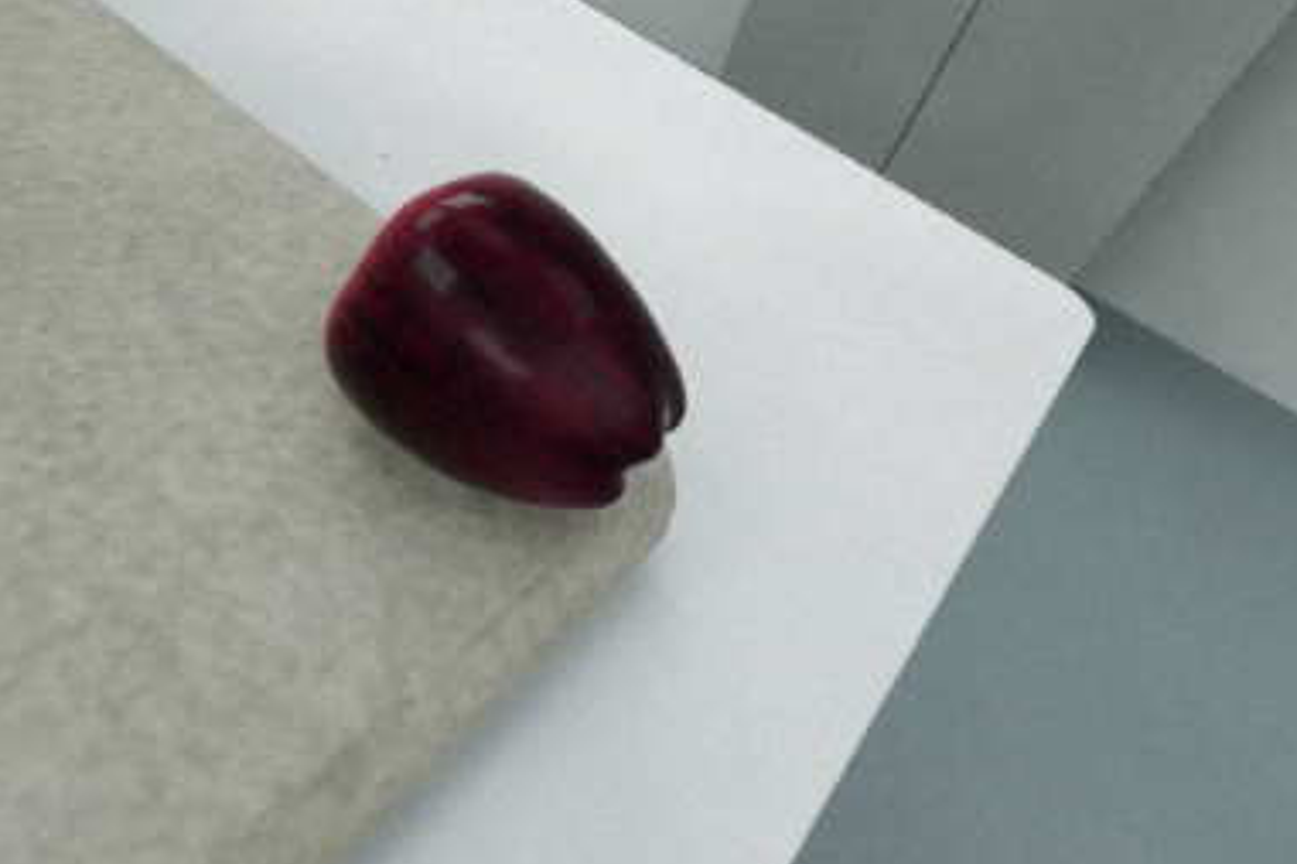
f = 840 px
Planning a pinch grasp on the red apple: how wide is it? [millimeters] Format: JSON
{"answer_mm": 73}
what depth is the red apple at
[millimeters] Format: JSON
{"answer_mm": 164}
